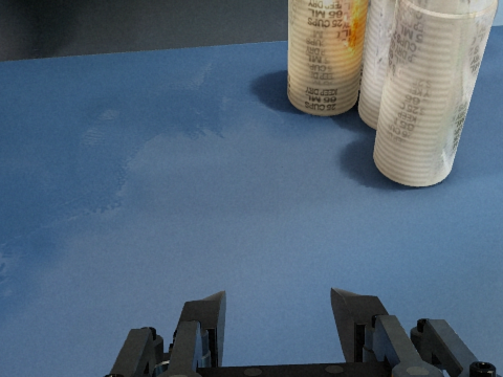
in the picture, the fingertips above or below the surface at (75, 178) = Below
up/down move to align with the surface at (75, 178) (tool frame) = Up 3.1 cm
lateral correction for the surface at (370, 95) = Right
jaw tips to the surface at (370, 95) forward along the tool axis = 19.2 cm
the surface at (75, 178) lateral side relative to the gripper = Left
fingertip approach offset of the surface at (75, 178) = 16.7 cm
